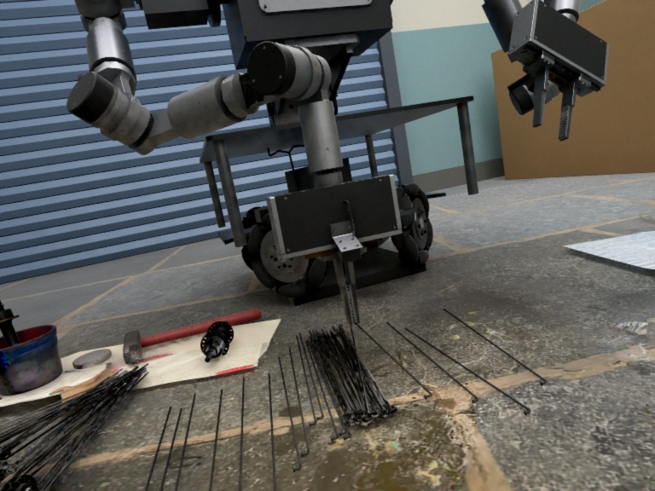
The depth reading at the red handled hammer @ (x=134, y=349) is 27 in.
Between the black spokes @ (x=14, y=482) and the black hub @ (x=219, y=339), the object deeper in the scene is the black hub.
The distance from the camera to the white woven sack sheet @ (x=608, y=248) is 32 in.
